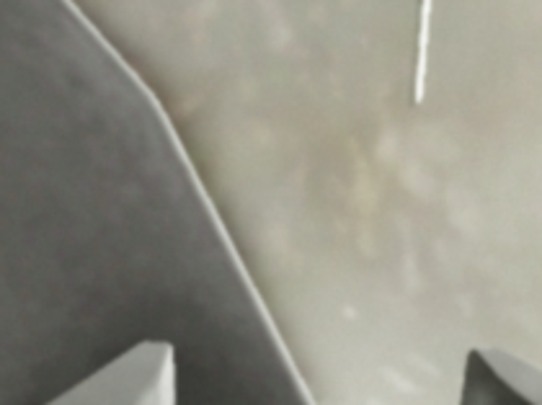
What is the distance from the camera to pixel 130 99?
0.411 feet

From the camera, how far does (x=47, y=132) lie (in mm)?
125

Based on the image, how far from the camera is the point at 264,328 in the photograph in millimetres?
139

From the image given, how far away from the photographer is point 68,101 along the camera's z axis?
12.4cm

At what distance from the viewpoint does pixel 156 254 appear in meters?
0.132

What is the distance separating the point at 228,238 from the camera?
5.32 inches

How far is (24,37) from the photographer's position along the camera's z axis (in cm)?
12.1

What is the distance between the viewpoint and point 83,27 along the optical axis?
0.123 meters

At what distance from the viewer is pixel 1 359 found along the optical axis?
0.435 feet
